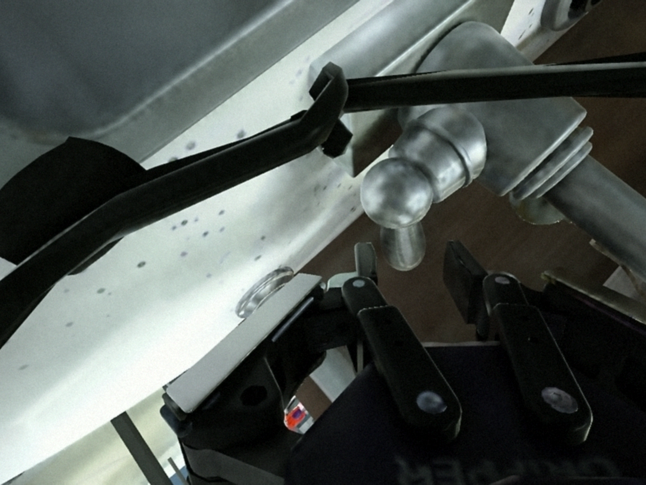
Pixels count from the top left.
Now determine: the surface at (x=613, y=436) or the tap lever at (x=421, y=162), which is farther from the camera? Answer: tap lever at (x=421, y=162)
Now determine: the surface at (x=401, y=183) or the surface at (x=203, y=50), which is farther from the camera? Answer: surface at (x=401, y=183)
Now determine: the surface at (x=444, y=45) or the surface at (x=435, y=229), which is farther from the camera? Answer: surface at (x=435, y=229)
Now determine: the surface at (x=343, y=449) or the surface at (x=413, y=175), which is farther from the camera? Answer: surface at (x=413, y=175)
